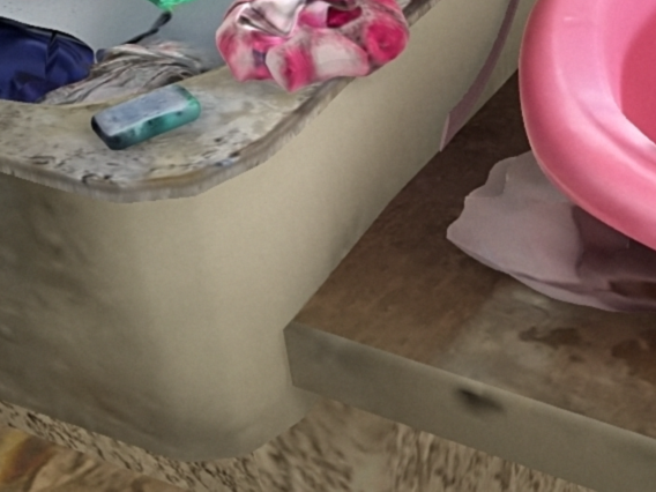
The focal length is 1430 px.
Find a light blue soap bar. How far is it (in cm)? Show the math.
Position in the image: (147, 111)
Endpoints: (98, 135), (194, 97)
Span in pixels = √((194 - 98)² + (135 - 97)²) = 103 px
Actual span ≈ 6.2 cm
Distance from the camera = focal length · actual span / span in pixels = 1430 · 6.2 / 103 = 86.1 cm
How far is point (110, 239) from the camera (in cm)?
85.1
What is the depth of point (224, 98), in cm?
89.9
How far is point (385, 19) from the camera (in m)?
0.91
